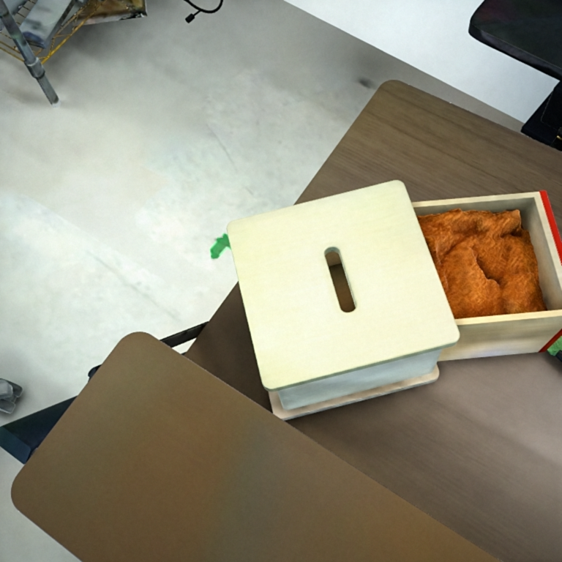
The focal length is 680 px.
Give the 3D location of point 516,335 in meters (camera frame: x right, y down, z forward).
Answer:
(0.193, 0.045, 0.559)

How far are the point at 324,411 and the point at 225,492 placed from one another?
0.17m

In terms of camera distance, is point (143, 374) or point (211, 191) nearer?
point (143, 374)

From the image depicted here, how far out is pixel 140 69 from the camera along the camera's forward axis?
5.632 ft

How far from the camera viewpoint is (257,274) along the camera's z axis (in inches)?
21.28

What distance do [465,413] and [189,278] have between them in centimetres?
94.5

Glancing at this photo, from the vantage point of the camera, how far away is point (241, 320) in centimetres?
64.5

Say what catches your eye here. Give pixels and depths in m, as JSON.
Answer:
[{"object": "wooden box", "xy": [349, 283], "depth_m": 0.532}]

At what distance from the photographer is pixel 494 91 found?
5.272 ft

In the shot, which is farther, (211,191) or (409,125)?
(211,191)

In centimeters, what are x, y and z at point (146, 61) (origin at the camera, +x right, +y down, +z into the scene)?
(-34.0, -55.5, 172.5)

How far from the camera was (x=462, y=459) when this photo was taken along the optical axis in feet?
1.89

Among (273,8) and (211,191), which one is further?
(273,8)

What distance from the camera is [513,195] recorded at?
573 millimetres

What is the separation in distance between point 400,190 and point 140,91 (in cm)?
127.4

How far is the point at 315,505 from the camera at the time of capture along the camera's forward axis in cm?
45.0

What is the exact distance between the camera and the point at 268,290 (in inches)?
21.02

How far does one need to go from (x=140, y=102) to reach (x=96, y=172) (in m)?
0.22
